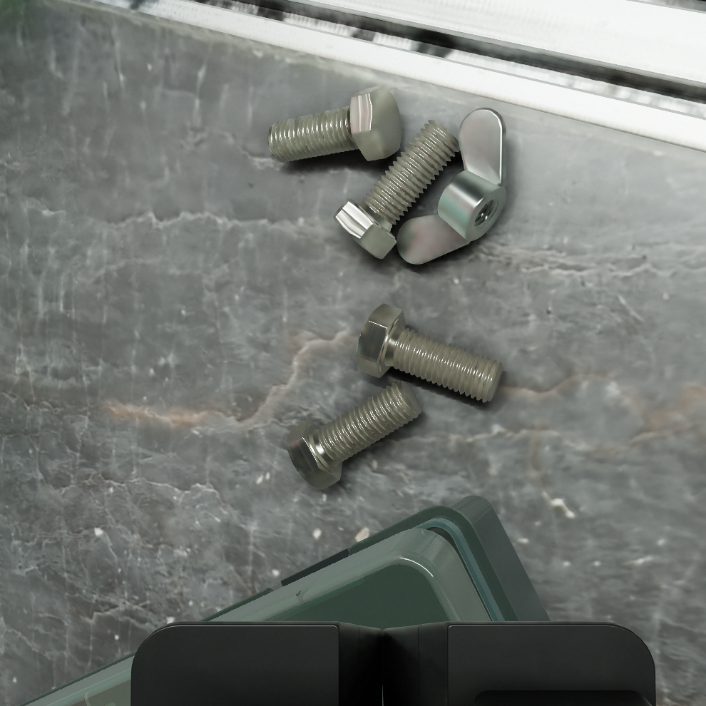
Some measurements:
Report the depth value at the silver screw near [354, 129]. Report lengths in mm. Its depth is about 230 mm.
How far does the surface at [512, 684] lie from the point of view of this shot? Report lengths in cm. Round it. That's 9 cm.
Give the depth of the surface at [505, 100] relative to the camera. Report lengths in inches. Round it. The depth is 9 in.
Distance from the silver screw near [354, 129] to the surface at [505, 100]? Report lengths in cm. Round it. 5 cm or so.
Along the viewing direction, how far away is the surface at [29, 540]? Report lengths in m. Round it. Looks like 0.33 m.
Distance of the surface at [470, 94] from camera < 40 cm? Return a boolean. true
